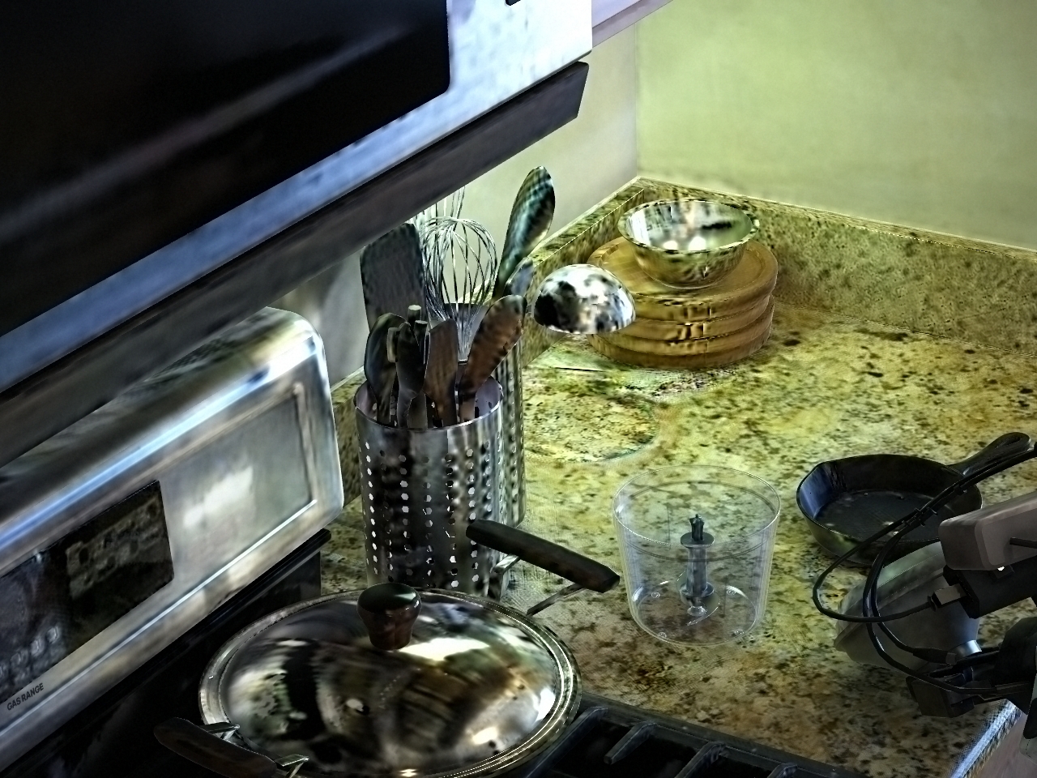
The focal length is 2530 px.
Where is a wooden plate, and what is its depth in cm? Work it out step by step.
Location: (728, 322)
Opposite edges: (626, 334), (763, 312)
Size in pixels = √((763 − 626)² + (334 − 312)²) = 139 px
Actual size ≈ 13.9 cm
Depth = focal length × actual size / size in pixels = 2530 × 13.9 / 139 = 253.0 cm
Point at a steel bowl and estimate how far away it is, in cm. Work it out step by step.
Location: (663, 227)
Opposite edges: (629, 243), (747, 243)
Size in pixels = 747 − 629 = 118 px
Actual size ≈ 11.6 cm
Depth = focal length × actual size / size in pixels = 2530 × 11.6 / 118 = 248.7 cm
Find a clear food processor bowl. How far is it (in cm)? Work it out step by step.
Location: (665, 604)
Opposite edges: (620, 555), (772, 555)
Size in pixels = 772 − 620 = 152 px
Actual size ≈ 12.1 cm
Depth = focal length × actual size / size in pixels = 2530 × 12.1 / 152 = 201.4 cm
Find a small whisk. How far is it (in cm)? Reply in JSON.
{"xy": [450, 220], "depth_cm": 208.7}
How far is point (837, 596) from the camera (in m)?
2.096
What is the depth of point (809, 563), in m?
2.146
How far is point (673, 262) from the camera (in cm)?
243.9
